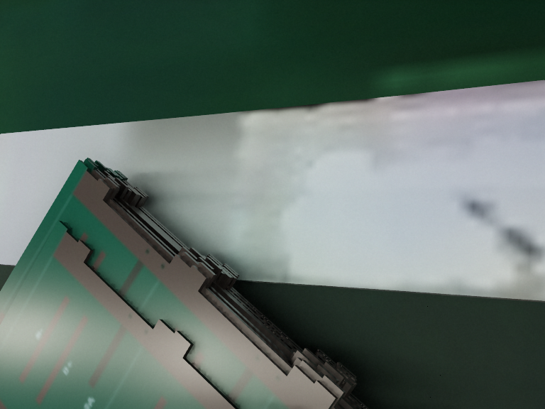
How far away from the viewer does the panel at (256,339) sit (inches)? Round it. The camera is 5 in from the panel at (256,339).
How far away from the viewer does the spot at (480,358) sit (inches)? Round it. The camera is 5 in from the spot at (480,358).
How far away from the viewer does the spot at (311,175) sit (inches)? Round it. The camera is 6 in from the spot at (311,175).
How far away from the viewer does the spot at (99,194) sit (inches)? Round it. The camera is 6 in from the spot at (99,194).
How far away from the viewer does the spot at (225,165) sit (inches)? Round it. The camera is 6 in from the spot at (225,165).
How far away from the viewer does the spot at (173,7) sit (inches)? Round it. The camera is 8 in from the spot at (173,7).
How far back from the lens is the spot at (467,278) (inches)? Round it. Close to 5 in.
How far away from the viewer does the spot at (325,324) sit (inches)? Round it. Estimated at 5 in.
